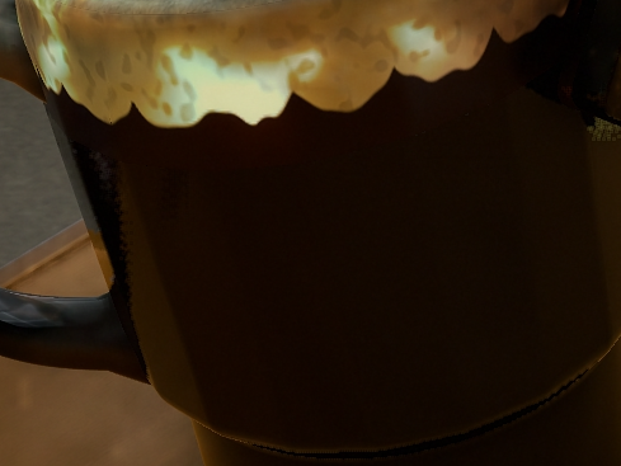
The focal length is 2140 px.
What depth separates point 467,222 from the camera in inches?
9.41

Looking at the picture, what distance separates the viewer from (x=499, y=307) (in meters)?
0.246

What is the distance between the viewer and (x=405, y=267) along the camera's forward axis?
0.240m

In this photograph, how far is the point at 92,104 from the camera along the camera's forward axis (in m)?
0.240

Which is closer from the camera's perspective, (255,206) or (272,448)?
(255,206)

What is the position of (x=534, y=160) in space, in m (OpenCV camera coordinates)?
(0.025, -0.008, 0.240)

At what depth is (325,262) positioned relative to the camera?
23.9 cm

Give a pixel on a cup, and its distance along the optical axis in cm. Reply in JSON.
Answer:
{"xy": [300, 104], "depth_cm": 22.7}

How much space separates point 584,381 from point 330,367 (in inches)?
1.46

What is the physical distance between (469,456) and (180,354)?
0.122ft

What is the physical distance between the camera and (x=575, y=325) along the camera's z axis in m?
0.254

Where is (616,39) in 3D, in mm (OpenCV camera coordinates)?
(33, -21, 231)

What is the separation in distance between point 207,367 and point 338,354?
0.019 meters

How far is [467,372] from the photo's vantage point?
0.817 feet

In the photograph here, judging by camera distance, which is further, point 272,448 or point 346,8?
point 272,448

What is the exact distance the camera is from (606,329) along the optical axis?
0.259m

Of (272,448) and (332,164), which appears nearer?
(332,164)

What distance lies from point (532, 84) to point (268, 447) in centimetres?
5.8
